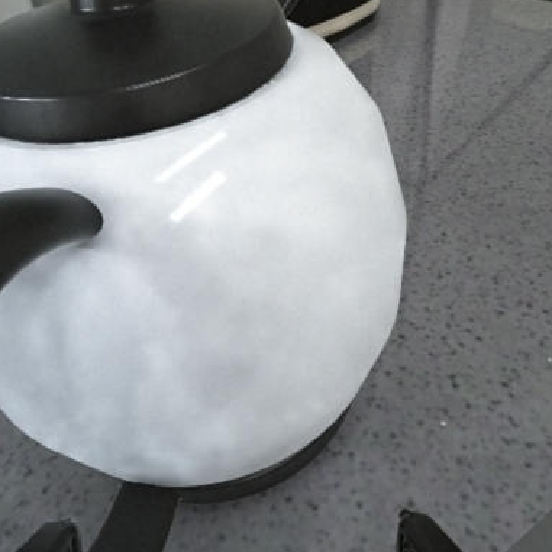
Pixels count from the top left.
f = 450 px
does the camera sit more than 50mm from the spot at 375,178
Answer:
Yes
what is distance between the spot at 176,226 and the kettle at pixel 93,262
In mm, please. Answer in a sentence.
Answer:
That's roughly 19mm.
How far from the camera would you say the kettle at pixel 93,262 is in mm? Answer in a sentence.
Answer:
The kettle at pixel 93,262 sits about 95mm away.
From the camera's viewpoint, is the spot at 380,165 closer in than the spot at 96,141?
Answer:
No
Which is the closer of the two, the spot at 383,29 or the spot at 176,226? Answer in a sentence.
Answer:
The spot at 176,226 sits closer.
Give me the depth of the spot at 122,80. In mm, please. Answer in a sentence.
Answer:
It's roughly 95mm from the lens.
Estimate the distance from the camera to the spot at 258,12. In mm, please. Tell me briefly.
Answer:
Somewhere near 118mm.
